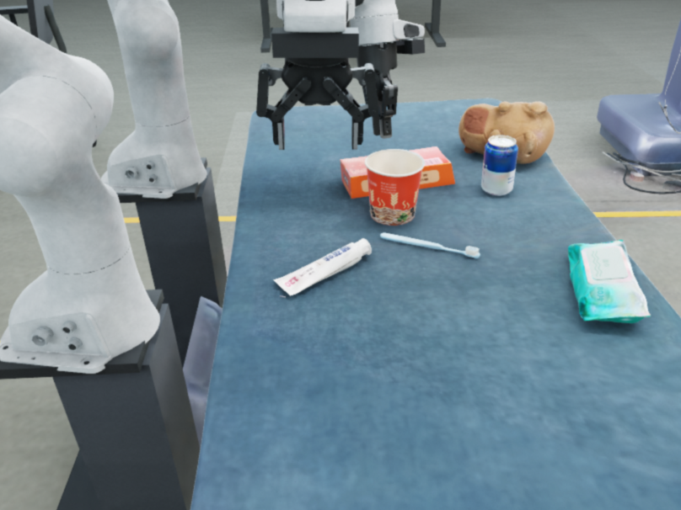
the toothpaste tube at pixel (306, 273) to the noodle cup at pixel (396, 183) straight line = 24.4 cm
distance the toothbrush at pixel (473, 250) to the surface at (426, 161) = 29.4 cm
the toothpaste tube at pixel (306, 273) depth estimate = 103.7 cm
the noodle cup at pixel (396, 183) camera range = 113.1 cm
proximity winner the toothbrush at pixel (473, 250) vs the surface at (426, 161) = the toothbrush at pixel (473, 250)
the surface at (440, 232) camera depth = 116.6 cm
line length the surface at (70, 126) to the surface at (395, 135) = 97.0 cm
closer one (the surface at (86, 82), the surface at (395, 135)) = the surface at (86, 82)
